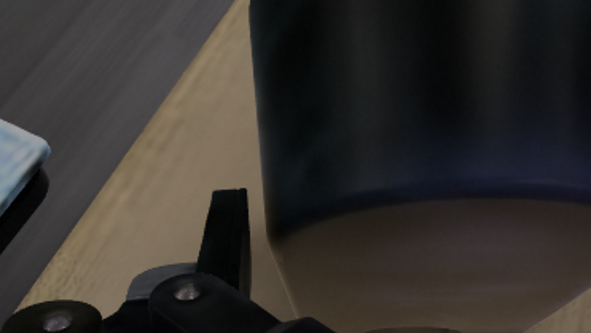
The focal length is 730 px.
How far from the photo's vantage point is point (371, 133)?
5.10 inches

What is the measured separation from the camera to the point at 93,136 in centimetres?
135.5

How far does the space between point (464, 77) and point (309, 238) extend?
0.148 ft

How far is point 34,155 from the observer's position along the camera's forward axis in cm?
46.6

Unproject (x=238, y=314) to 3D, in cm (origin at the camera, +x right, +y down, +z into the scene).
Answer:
(-0.8, 2.1, 10.5)

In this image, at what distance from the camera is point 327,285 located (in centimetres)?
18.9

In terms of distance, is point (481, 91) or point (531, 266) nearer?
point (481, 91)

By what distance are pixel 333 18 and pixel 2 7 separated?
61.14 inches

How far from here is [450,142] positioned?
0.124 meters

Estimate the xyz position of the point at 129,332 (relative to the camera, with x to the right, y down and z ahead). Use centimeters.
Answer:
(-2.6, 2.6, 11.4)

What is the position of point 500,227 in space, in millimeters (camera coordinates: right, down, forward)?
(39, 11, 138)

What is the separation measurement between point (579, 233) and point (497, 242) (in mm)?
16

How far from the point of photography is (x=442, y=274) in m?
0.176

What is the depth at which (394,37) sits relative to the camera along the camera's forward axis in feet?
0.432

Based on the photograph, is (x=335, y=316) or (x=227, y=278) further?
(x=335, y=316)

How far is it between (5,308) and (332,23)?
1184mm

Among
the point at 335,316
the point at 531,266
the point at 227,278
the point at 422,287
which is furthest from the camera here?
the point at 335,316

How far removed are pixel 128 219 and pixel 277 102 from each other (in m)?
0.166

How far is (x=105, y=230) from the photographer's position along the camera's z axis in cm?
29.7

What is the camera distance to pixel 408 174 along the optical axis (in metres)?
0.125

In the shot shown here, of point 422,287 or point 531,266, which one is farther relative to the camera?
point 422,287

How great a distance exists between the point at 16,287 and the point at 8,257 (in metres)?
0.059

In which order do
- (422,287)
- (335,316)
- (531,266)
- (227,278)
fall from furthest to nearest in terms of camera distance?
(335,316) > (422,287) > (531,266) > (227,278)
